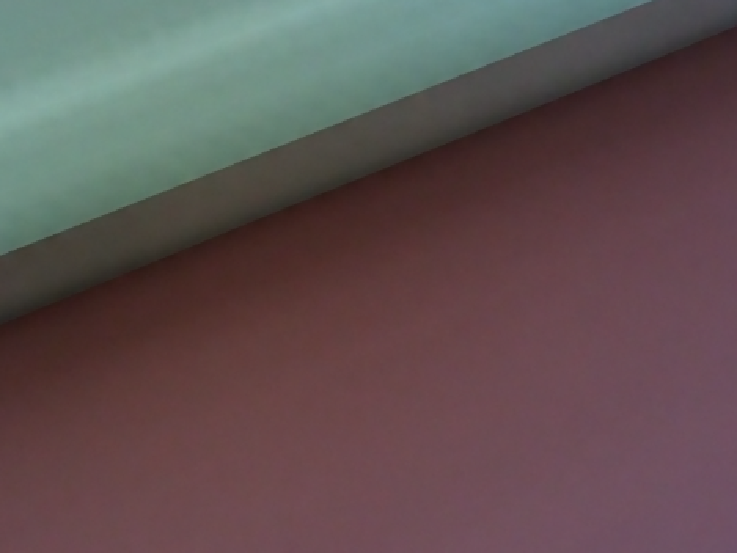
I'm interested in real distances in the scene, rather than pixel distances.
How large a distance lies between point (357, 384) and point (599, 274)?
13 millimetres

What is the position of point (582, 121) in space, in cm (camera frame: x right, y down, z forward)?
(1.0, -0.7, 7.1)

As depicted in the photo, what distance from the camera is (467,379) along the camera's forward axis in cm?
6.3

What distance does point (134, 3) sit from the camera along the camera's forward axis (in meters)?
0.065

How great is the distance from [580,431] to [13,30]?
30 millimetres

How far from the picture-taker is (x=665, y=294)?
6.6 centimetres

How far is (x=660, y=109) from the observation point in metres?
0.072

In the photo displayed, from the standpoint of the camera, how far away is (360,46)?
0.065 metres

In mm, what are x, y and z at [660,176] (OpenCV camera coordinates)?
(14, -5, 70)

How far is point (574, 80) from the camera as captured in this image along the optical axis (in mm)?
71

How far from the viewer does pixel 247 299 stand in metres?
0.063

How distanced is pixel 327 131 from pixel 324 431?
1.3cm

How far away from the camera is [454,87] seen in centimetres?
6.6

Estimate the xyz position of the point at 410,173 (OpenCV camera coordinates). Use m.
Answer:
(0.002, -0.005, 0.068)

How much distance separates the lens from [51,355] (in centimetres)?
6.1
